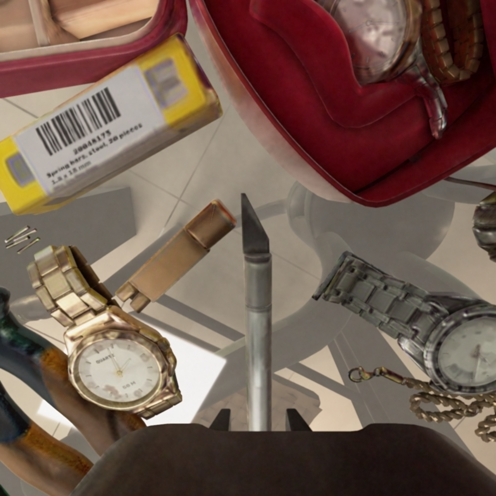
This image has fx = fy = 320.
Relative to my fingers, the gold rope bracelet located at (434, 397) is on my right.
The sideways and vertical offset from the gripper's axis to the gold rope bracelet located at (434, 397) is 92 millimetres right and 10 millimetres down.
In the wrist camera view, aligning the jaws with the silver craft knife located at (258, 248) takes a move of 0 millimetres right and 70 millimetres up.
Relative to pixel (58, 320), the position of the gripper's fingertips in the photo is lower.
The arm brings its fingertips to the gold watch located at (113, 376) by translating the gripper 66 millimetres left, 12 millimetres up and 12 millimetres forward.
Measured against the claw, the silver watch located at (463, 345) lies right.
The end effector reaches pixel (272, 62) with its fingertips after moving 5 millimetres right, 142 millimetres up and 18 millimetres forward.
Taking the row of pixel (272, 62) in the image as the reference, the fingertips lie below it.
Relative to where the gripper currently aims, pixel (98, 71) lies 59 millimetres left and 139 millimetres up.
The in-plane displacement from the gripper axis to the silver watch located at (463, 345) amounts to 88 millimetres right and 31 millimetres up.
